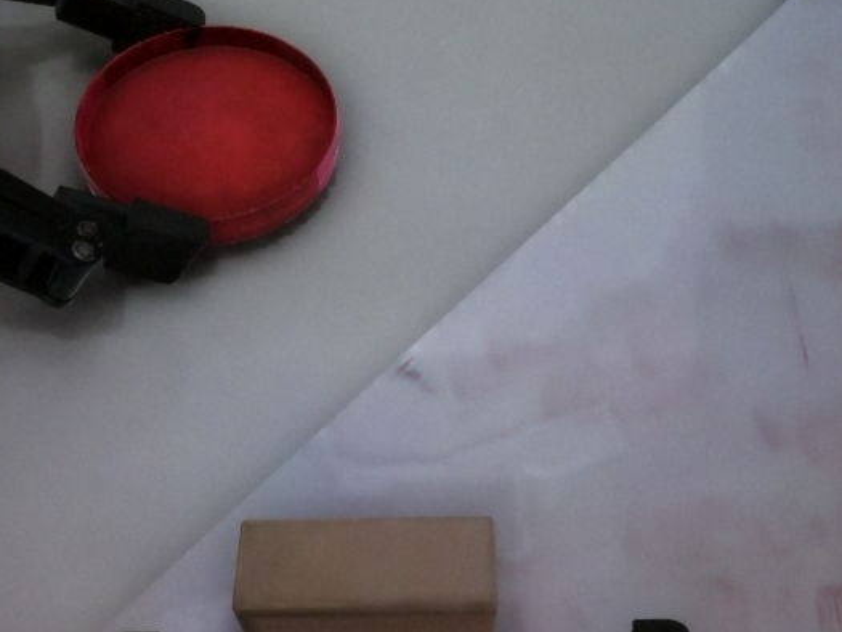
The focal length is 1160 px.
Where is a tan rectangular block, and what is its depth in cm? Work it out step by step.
Location: (347, 619)
Edge pixels: (232, 595), (498, 592)
Apparent size = √((498 − 232)² + (595 − 592)²) = 266 px
Actual size ≈ 4.5 cm
Depth = focal length × actual size ÷ apparent size = 1160 × 4.5 ÷ 266 = 19.6 cm
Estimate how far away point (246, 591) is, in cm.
19.7
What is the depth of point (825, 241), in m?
0.28
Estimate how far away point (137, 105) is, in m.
0.28
